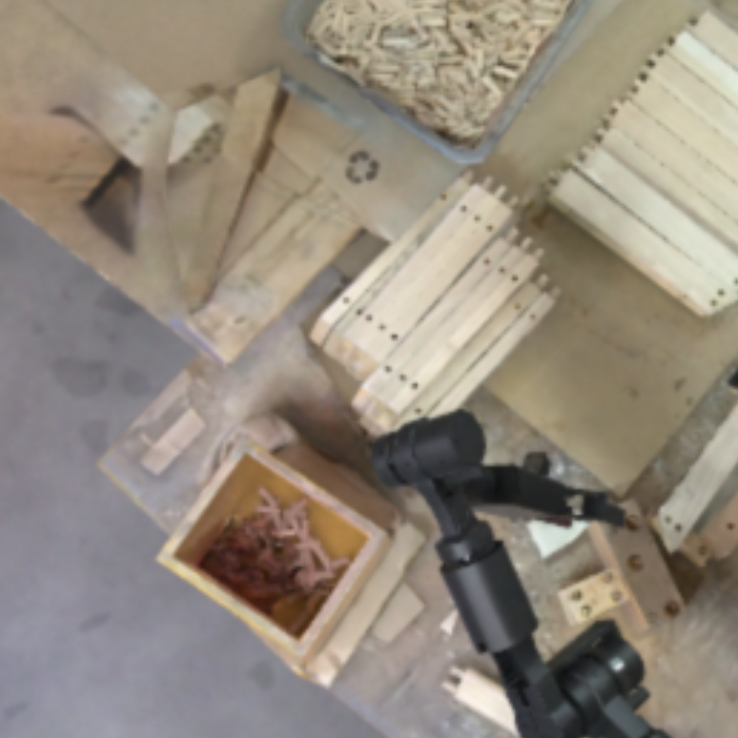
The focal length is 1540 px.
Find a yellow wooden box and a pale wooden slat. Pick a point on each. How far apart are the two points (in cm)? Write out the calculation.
Yellow wooden box: at (218, 510), depth: about 187.7 cm
Pale wooden slat: at (685, 513), depth: about 192.7 cm
Gap across the image: about 57.2 cm
Depth gap = 192.7 - 187.7 = 5.0 cm
Total distance = sqrt(gap across the image^2 + depth gap^2) = sqrt(57.2^2 + 5.0^2) = 57.4 cm
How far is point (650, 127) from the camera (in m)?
2.132
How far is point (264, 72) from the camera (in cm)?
202.1
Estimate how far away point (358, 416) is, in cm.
202.0
